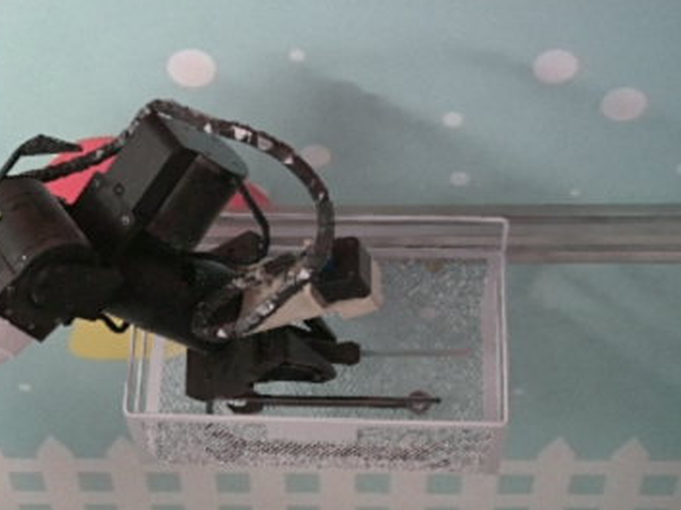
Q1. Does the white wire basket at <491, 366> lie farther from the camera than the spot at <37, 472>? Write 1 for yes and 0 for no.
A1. 0

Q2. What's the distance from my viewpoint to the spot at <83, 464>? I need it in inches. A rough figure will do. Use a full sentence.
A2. The distance from the camera to the spot at <83, 464> comes out to 52 inches.

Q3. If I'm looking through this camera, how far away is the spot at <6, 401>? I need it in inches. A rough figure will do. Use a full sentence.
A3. The distance from the camera to the spot at <6, 401> comes out to 50 inches.

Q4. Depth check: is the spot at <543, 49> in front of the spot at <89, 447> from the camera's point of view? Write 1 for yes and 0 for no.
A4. 1

